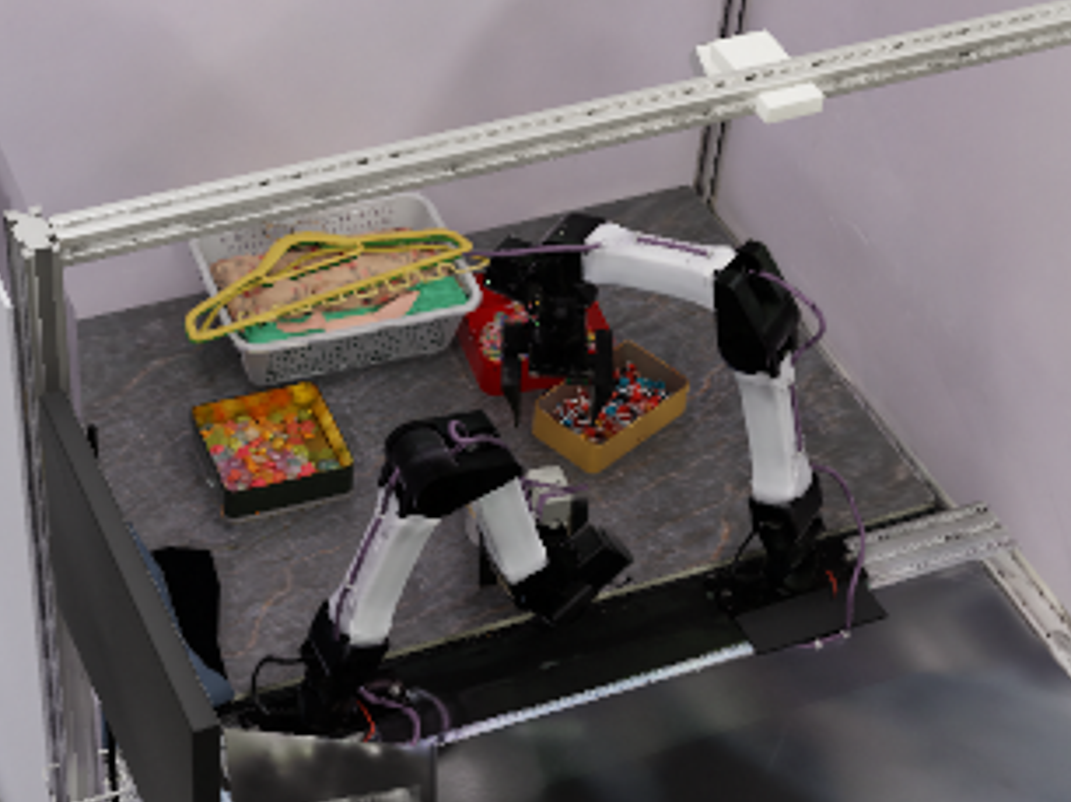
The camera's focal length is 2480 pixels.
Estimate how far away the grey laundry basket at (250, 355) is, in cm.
326.3
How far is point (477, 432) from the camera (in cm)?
271.0
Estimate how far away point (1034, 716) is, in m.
2.920
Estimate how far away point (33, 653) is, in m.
2.279
